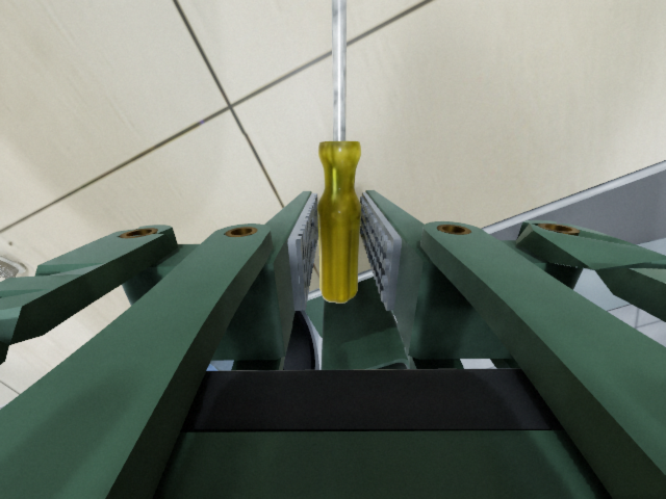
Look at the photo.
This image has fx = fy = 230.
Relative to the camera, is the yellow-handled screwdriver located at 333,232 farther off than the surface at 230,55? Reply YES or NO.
NO

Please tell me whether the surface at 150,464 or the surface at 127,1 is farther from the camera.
The farther one is the surface at 127,1.

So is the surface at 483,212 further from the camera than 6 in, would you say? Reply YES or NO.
YES

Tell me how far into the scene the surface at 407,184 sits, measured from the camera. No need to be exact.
Its depth is about 7 in.

